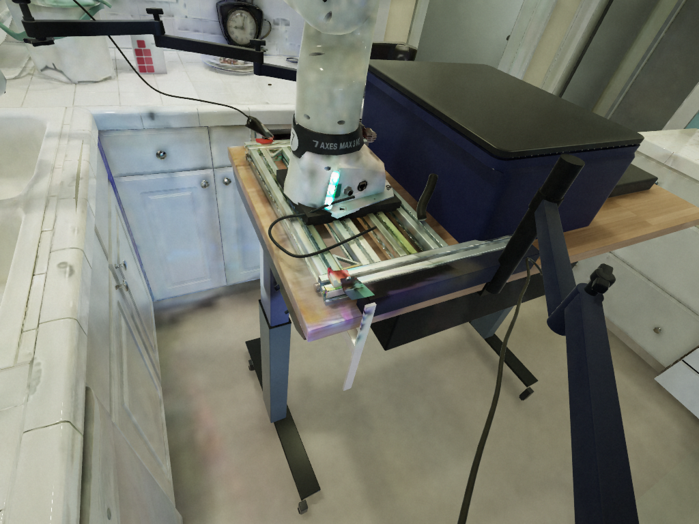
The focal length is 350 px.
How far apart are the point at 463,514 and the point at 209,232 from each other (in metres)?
1.383

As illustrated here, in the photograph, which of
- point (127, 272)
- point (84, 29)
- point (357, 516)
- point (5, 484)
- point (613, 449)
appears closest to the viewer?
point (613, 449)

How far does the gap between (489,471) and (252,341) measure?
41.37 inches

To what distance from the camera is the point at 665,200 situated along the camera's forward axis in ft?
3.292

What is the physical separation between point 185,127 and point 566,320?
3.837ft

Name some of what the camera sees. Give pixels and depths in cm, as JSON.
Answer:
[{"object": "cabinet door", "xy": [169, 245], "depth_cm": 136.1}, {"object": "dishwasher door", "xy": [107, 458], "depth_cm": 48.7}, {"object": "dark rectangular box", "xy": [540, 118], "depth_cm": 69.8}]

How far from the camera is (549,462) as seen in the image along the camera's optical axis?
53.69 inches

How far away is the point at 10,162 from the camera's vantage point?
0.952 meters

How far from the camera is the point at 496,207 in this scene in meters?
0.621

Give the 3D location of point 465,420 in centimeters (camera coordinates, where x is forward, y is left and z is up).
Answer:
(143.6, -47.5, -65.2)

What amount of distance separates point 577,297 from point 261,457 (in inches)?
48.33

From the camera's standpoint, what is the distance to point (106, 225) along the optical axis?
0.911 metres

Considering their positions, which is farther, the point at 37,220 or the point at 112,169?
the point at 112,169

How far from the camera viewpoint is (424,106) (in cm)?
68.1

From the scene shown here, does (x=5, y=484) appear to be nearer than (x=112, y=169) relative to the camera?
Yes

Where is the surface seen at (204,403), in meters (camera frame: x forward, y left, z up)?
(1.330, 0.552, -0.539)

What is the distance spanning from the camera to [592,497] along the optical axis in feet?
0.661

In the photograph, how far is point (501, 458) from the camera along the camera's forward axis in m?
1.348
